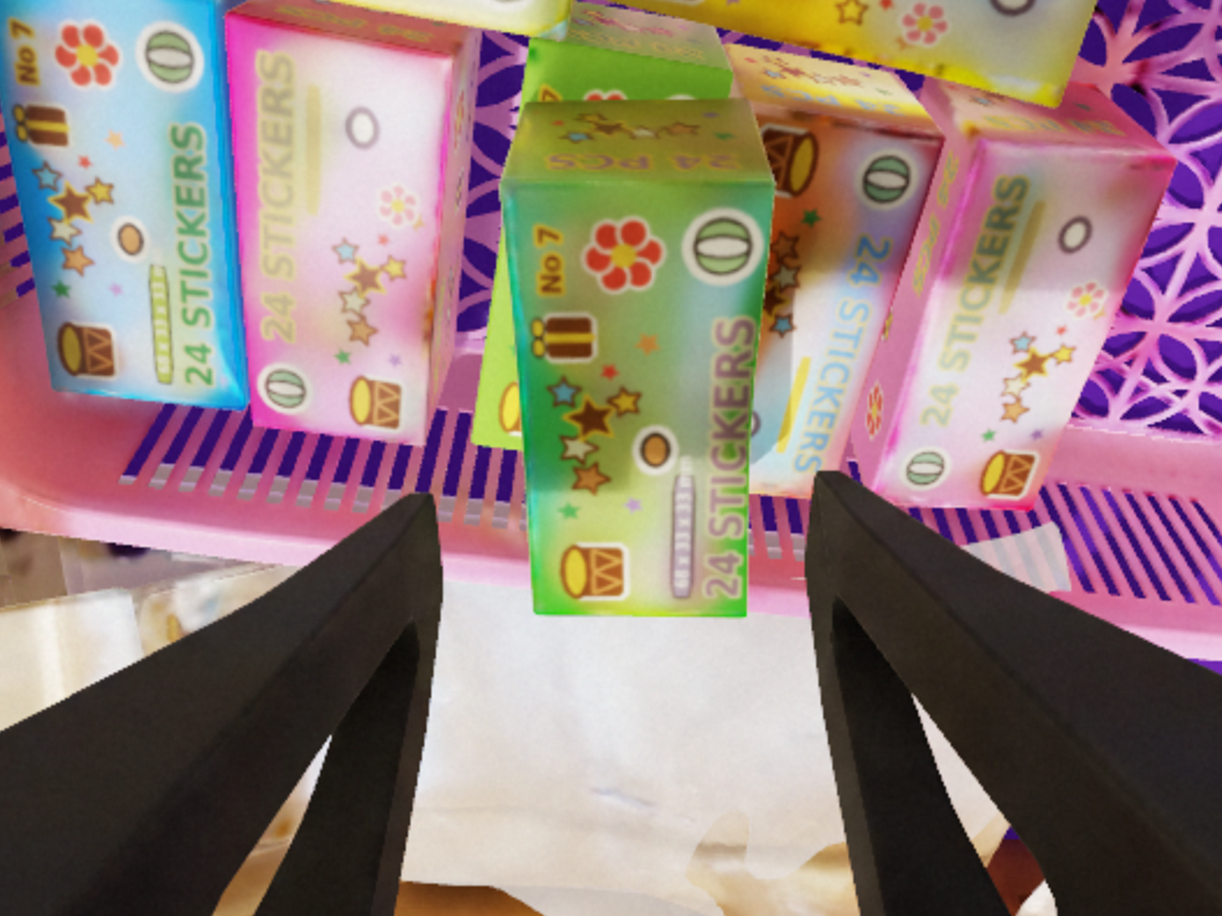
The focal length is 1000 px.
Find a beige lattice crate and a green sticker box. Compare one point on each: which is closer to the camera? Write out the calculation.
Beige lattice crate: pixel (19, 560), depth ≈ 20.3 cm
Green sticker box: pixel (590, 235), depth ≈ 11.5 cm
Depths: 11.5 < 20.3
Closer to the camera: green sticker box
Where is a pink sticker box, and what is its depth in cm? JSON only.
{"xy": [335, 105], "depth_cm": 13.9}
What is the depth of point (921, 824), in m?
0.090
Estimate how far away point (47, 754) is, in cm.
5.6
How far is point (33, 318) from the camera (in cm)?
17.3
